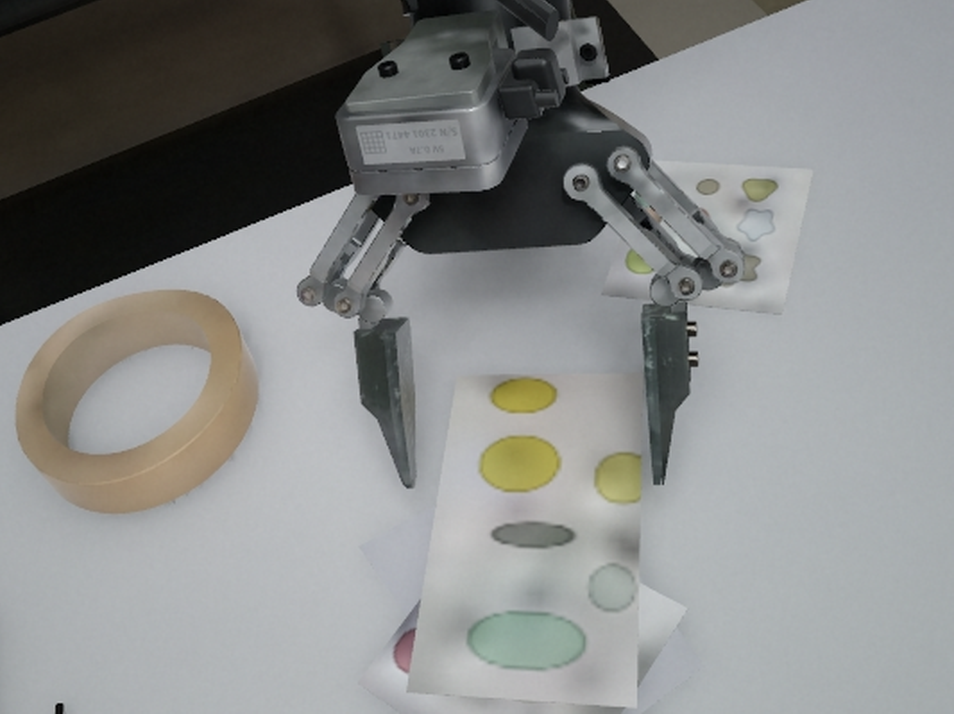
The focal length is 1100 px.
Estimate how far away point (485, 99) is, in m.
0.271
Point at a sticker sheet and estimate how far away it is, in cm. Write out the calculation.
Position in the image: (528, 503)
Opposite edges: (431, 534), (640, 540)
Size in the image = √((640 - 431)² + (540 - 534)²) = 209 px
True size ≈ 7.2 cm
Depth = focal length · true size / size in the image = 1100 · 7.2 / 209 = 37.9 cm
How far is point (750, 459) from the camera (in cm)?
38.6
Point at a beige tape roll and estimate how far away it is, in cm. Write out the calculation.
Position in the image: (142, 315)
Opposite edges: (26, 456), (246, 346)
Size in the image = √((246 - 26)² + (456 - 346)²) = 246 px
True size ≈ 9.8 cm
Depth = focal length · true size / size in the image = 1100 · 9.8 / 246 = 43.8 cm
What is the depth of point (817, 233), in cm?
44.2
